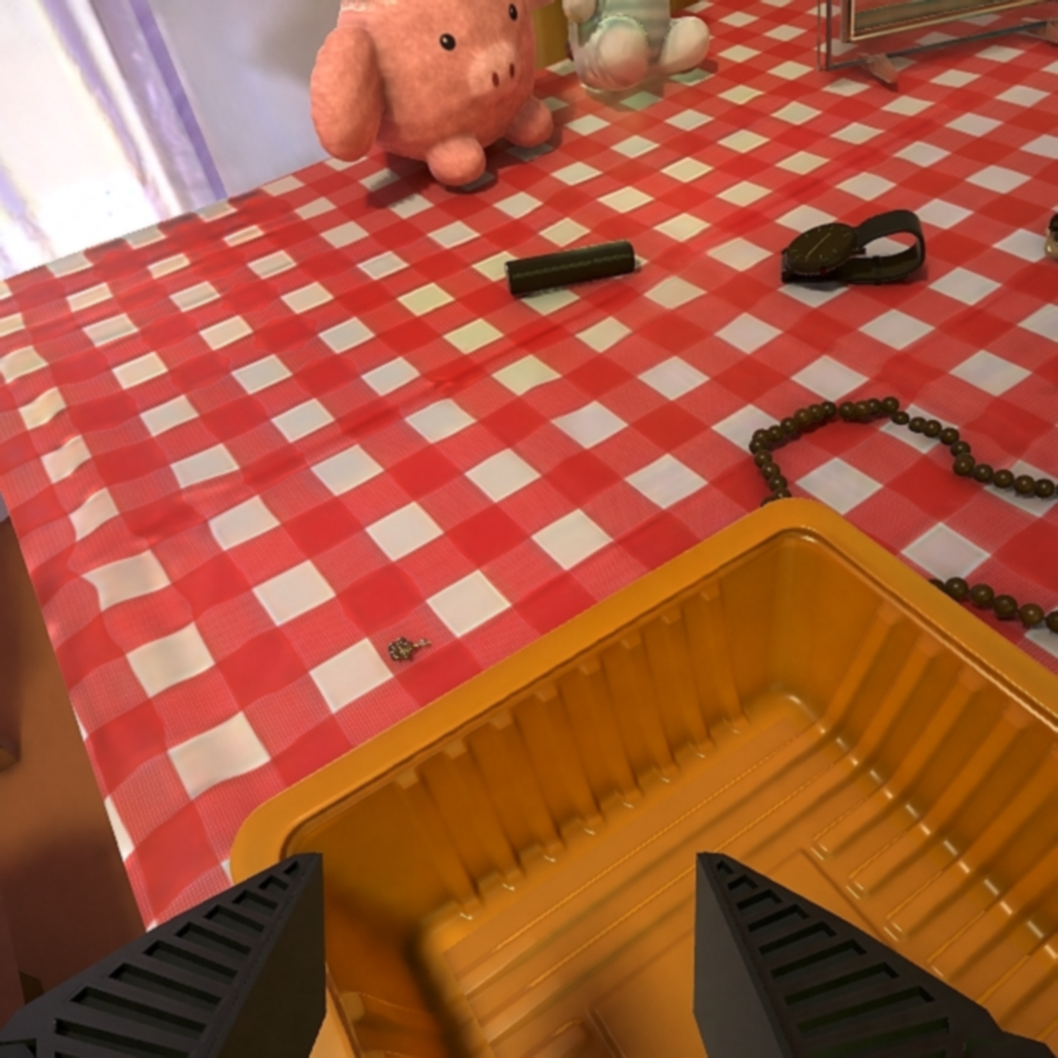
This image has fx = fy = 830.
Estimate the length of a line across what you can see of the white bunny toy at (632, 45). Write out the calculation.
Physical span ≈ 11.3 cm
Edge pixels: (565, 45), (709, 45)
Span in the image = 709 − 565 = 144 px
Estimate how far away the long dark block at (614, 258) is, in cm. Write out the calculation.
Physical span ≈ 2.5 cm
Edge pixels: (592, 263), (634, 255)
Span in the image = √((634 − 592)² + (263 − 255)²) = 43 px
Depth = focal length × physical span / span in the image = 830 × 2.5 / 43 = 48.3 cm
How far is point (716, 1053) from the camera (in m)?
0.118
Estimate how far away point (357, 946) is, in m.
0.214
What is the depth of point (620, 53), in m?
0.579
